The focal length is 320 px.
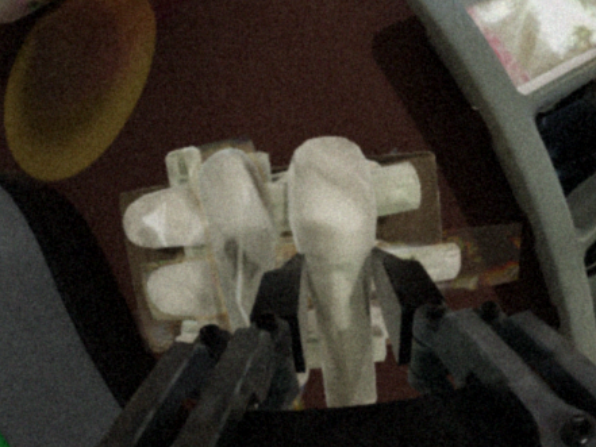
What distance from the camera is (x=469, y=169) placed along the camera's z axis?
275 mm

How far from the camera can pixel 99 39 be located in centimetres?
28.7

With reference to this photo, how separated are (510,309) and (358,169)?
0.284m

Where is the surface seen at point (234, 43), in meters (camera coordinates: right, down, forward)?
(-0.064, -0.177, 0.279)

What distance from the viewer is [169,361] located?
0.170 ft

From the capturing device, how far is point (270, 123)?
0.284m

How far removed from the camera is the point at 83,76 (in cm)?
29.2

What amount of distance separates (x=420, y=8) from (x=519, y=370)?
233 mm

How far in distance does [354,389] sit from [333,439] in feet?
0.338

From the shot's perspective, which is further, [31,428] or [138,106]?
[138,106]

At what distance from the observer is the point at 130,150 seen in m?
0.296

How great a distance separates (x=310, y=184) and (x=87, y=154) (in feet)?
0.999

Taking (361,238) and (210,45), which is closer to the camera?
(361,238)

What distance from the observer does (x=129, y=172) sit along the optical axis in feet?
0.978

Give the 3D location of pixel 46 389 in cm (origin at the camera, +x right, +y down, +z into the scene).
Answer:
(-17.8, 11.4, 15.5)

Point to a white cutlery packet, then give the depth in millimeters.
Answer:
(334,197), 120 millimeters

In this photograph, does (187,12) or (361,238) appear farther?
(187,12)

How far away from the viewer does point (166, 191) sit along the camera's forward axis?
0.164 metres
